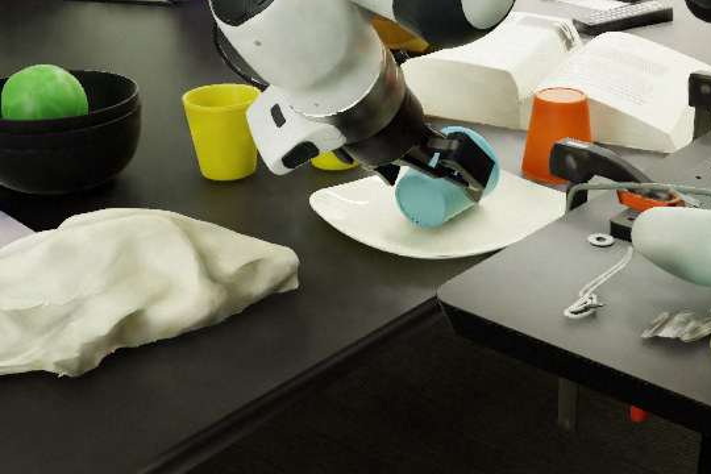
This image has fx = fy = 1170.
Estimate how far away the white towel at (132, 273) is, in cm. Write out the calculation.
Physical span: about 10.9 cm
Endpoints: (108, 209), (158, 339)
Span in the image = sqrt((158 - 108)^2 + (339 - 209)^2) = 139 px
Depth = focal length * physical span / span in the image = 1170 * 10.9 / 139 = 91.7 cm
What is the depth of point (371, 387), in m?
2.188
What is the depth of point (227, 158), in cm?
118.2
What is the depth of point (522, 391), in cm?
218.0
